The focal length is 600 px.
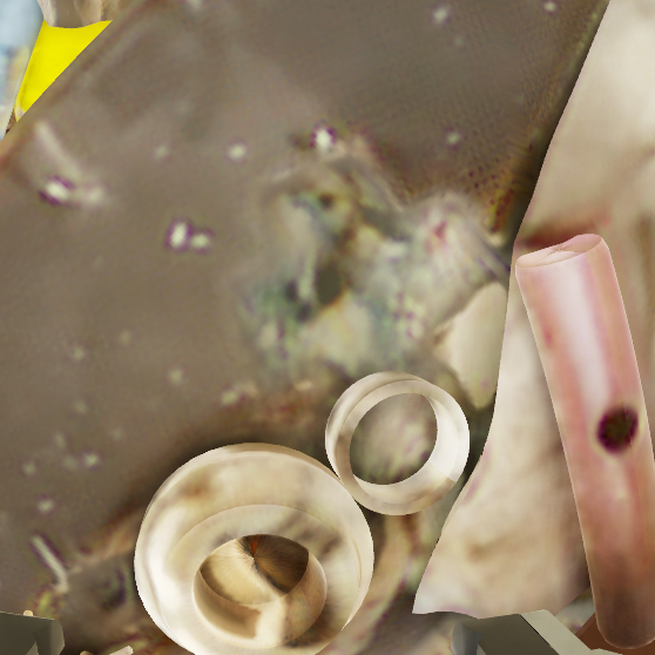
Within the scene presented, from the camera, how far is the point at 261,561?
12.1 centimetres

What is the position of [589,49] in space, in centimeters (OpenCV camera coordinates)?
(6.6, -6.9, 12.9)

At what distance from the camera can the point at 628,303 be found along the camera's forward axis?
0.111m

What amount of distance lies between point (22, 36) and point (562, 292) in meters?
0.443

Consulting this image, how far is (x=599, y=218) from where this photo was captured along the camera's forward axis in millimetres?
109

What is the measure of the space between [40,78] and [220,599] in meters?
0.443

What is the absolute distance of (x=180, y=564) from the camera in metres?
0.102

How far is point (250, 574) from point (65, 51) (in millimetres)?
438

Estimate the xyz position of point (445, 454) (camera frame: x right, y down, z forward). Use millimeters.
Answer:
(26, 27, 126)

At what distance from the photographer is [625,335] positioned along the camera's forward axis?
0.320ft

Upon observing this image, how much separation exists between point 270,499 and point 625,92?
0.405ft

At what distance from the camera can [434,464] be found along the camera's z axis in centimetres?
12.9

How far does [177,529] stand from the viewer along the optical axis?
0.339 feet

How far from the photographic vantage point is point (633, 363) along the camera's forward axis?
99 millimetres
